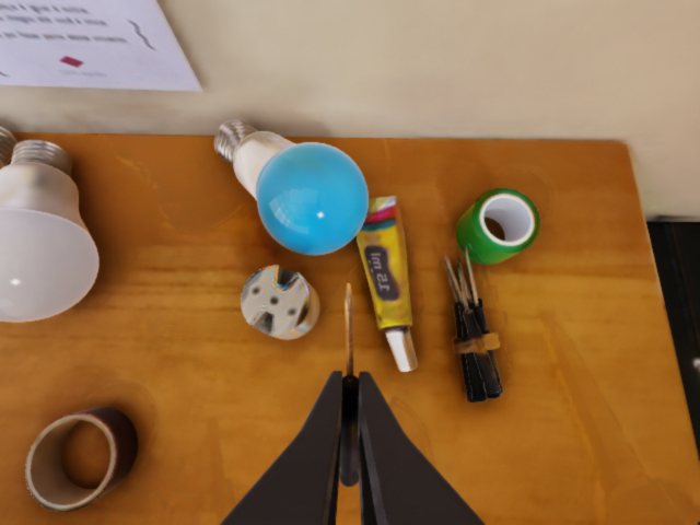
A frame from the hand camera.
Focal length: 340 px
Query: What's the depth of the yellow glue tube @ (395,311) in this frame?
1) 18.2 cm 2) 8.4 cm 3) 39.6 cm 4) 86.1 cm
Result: 1
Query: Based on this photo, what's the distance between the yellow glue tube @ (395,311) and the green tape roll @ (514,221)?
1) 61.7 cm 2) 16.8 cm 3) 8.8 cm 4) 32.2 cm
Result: 3
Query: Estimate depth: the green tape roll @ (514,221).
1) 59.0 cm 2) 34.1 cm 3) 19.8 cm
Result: 3
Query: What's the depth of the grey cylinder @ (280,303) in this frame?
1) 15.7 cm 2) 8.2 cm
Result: 1
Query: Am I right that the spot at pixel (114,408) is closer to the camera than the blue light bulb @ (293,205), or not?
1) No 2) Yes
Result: 1
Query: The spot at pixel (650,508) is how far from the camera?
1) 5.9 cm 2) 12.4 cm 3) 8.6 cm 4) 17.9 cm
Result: 4
